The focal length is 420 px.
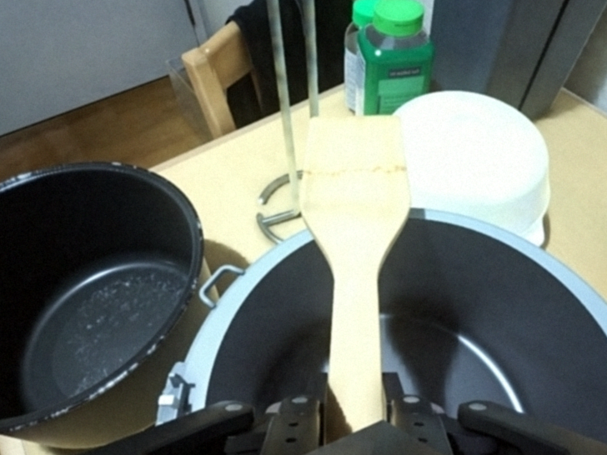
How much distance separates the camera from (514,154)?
39.6 cm

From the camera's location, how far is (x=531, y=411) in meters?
0.316

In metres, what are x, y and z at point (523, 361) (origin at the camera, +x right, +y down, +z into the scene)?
(0.174, 0.105, 0.312)

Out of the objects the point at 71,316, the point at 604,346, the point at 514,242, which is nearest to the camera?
the point at 604,346

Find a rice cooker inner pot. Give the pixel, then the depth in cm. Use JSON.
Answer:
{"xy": [87, 337], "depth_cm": 47.1}

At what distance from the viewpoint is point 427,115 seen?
1.442 ft

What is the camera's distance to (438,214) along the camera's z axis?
0.280 m

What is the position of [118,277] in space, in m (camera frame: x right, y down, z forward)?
(-0.205, 0.058, 0.515)

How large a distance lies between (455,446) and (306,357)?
0.866 ft

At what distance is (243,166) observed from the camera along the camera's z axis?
2.034 feet

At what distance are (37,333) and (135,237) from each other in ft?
0.446

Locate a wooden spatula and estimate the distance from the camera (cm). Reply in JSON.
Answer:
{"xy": [353, 177], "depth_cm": 23.2}

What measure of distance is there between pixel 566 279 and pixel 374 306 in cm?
14.7

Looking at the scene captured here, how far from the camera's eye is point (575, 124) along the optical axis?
2.048 ft

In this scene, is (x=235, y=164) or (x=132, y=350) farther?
(x=235, y=164)

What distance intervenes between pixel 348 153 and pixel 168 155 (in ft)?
5.500

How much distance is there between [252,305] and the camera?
0.884 ft

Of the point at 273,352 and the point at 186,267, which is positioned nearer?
the point at 273,352

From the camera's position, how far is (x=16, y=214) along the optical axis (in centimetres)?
43.3

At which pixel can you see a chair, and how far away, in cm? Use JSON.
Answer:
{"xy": [226, 63], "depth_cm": 65.5}
